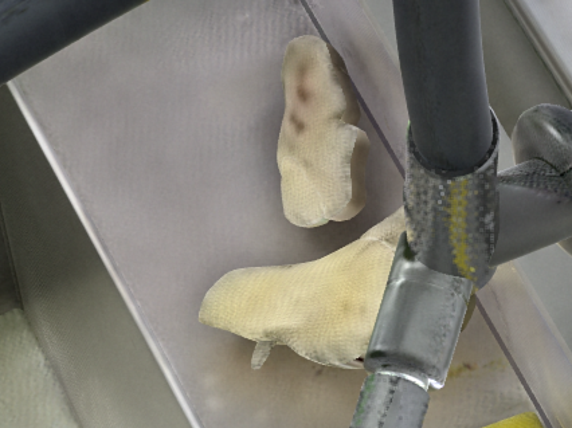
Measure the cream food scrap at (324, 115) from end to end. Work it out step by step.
Physical span ~ 5.7 cm
Opposite edges: (319, 225), (328, 43)
Span in the image = sqrt((328 - 319)**2 + (225 - 43)**2) = 182 px
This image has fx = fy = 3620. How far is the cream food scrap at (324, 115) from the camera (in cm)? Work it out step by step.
Depth = focal length * physical span / span in the image = 3620 * 5.7 / 182 = 113.4 cm
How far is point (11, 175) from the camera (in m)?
1.242
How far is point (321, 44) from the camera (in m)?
1.114
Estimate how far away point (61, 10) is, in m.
0.681
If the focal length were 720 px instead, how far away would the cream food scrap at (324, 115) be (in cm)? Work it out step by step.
Depth = focal length * physical span / span in the image = 720 * 5.7 / 182 = 22.5 cm
